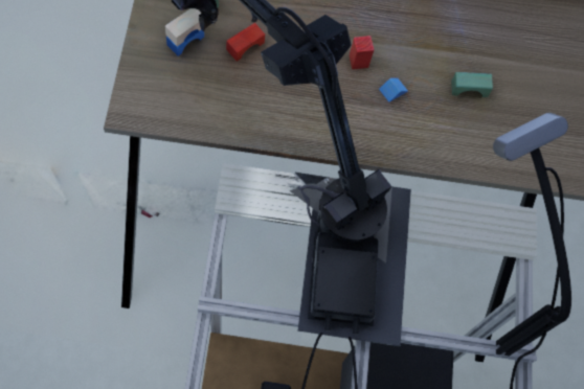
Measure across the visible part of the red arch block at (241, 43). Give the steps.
Real size ≈ 6.7 cm
Opposite edges: (229, 52), (262, 30)
Apparent size = √((262 - 229)² + (52 - 30)²) = 40 px
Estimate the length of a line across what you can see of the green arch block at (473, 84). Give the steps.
Real size ≈ 6.7 cm
Opposite edges: (451, 83), (492, 85)
Apparent size = √((492 - 451)² + (85 - 83)²) = 41 px
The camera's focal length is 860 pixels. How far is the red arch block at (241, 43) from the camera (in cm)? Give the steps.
Distance = focal length × real size / apparent size = 860 × 6.7 / 40 = 144.1 cm
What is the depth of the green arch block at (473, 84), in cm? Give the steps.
Distance = focal length × real size / apparent size = 860 × 6.7 / 41 = 140.5 cm
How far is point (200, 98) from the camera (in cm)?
141.9
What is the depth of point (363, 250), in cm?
126.0
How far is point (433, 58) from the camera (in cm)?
146.7
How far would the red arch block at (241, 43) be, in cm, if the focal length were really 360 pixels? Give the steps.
Distance = focal length × real size / apparent size = 360 × 6.7 / 40 = 60.3 cm
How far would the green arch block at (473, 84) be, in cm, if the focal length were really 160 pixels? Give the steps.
Distance = focal length × real size / apparent size = 160 × 6.7 / 41 = 26.1 cm
